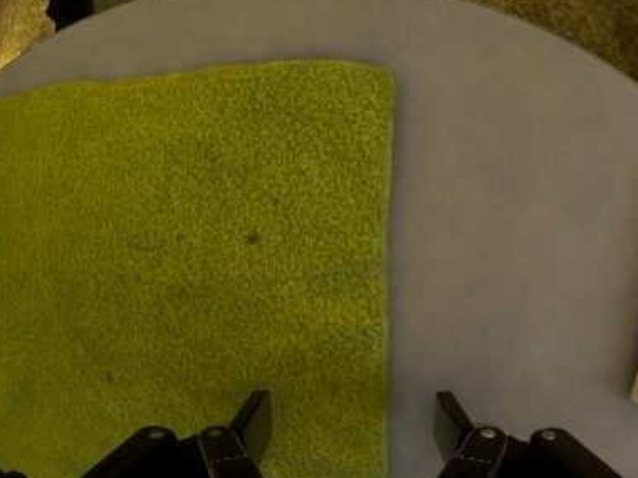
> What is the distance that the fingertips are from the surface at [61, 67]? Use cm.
About 24.3 centimeters.
